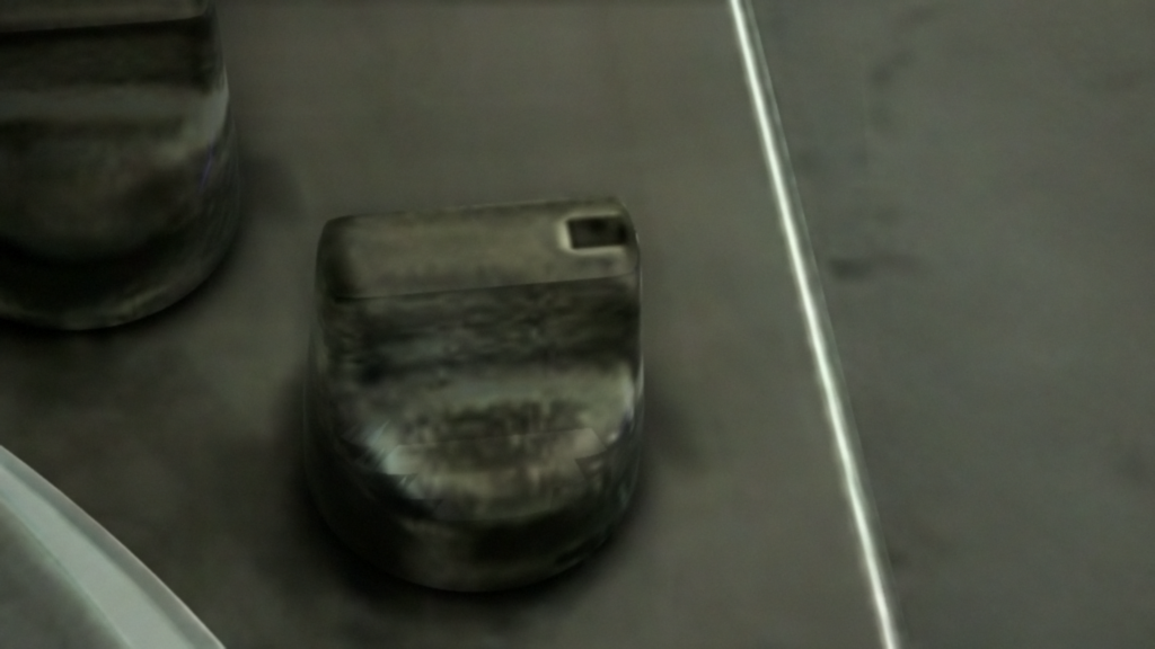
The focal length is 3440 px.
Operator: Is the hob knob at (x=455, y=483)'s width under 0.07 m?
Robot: yes
